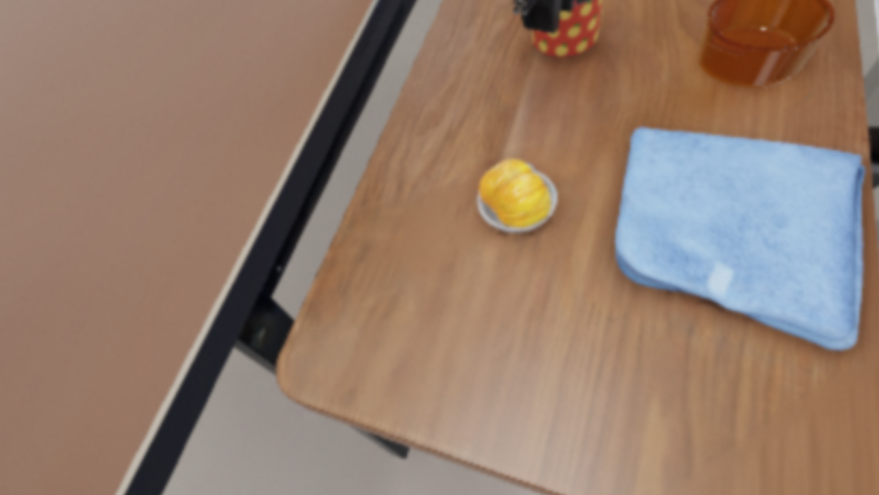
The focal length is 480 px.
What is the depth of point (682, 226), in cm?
35.1
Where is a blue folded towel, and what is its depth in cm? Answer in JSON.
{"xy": [790, 253], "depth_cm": 32.4}
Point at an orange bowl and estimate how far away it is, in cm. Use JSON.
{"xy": [772, 50], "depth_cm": 37.4}
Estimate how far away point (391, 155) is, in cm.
47.7
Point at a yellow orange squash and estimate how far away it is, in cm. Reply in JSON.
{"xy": [511, 202], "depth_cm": 37.7}
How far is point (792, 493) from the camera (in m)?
0.27
